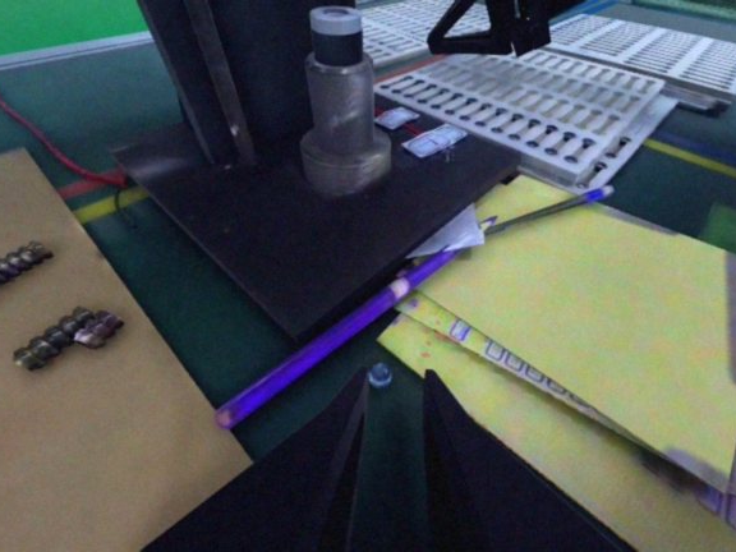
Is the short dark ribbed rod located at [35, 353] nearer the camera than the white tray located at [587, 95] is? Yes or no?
Yes.
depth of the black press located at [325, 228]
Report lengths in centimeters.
About 18.6 cm.
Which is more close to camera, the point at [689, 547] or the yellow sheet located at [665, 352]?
The point at [689, 547].
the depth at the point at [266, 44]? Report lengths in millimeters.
About 206 mm.
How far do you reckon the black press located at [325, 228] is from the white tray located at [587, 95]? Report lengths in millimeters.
About 304 mm.
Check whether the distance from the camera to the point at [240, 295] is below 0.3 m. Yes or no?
Yes.
